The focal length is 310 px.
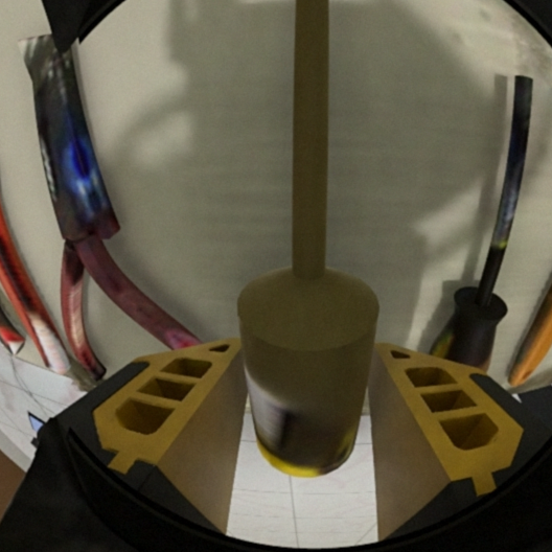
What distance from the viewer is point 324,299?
0.067m

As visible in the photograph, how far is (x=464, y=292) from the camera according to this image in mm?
98

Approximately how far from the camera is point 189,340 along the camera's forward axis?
11.8cm

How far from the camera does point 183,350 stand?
8.4cm

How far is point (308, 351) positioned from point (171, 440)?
0.032 meters

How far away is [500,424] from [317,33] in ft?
0.266

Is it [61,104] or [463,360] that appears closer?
[61,104]

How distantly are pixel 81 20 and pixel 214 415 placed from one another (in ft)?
0.240

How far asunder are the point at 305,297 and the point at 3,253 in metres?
0.149

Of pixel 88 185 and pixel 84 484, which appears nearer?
pixel 84 484

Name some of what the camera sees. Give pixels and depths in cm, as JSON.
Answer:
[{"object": "red handled pliers", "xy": [88, 227], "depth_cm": 9.7}]

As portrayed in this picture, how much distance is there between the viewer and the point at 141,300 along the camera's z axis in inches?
4.33

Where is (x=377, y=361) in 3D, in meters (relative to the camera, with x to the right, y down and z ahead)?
(0.029, 0.025, 0.083)

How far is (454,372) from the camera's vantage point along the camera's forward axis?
66 millimetres

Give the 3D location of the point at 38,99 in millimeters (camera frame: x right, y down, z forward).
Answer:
(-86, -57, 72)

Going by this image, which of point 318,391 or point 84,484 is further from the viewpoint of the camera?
point 318,391

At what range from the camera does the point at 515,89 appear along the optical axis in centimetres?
5.5

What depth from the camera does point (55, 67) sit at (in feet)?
0.216
